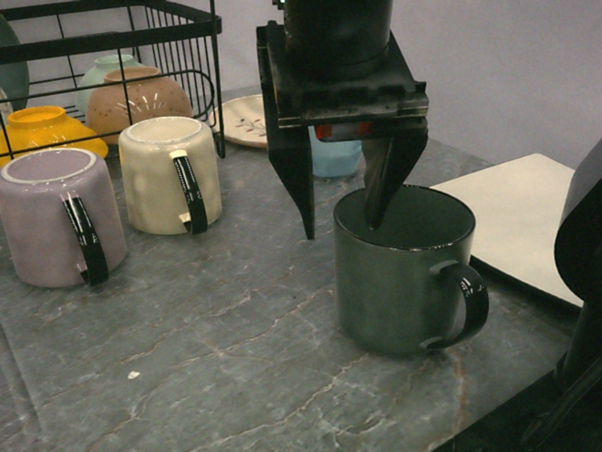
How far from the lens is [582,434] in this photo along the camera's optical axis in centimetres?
28.6

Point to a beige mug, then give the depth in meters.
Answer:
[177,201], 0.502 meters

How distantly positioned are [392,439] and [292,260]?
0.196 m

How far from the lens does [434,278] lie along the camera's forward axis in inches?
13.30

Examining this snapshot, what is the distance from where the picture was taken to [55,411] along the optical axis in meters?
0.338

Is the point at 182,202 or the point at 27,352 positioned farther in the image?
the point at 182,202

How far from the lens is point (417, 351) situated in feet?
1.206

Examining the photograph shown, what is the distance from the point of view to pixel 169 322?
0.410 m

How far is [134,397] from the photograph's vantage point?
347mm

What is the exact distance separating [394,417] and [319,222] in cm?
23.9

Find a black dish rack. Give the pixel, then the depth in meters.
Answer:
(46,49), 0.507 meters

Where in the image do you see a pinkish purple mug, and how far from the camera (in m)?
(61, 218), 0.423 m

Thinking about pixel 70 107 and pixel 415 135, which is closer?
pixel 415 135

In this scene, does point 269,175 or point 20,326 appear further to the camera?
point 269,175

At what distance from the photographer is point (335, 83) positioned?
299 millimetres

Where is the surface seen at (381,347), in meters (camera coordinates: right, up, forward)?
(0.052, -0.079, 0.368)

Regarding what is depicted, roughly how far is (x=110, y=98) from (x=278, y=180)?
21.2 cm

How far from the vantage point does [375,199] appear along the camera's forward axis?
0.339 metres

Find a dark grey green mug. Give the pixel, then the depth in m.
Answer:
(400, 275), 0.335 m

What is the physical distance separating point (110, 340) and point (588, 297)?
0.300 metres

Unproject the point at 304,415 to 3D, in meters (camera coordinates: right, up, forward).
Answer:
(0.002, -0.112, 0.333)
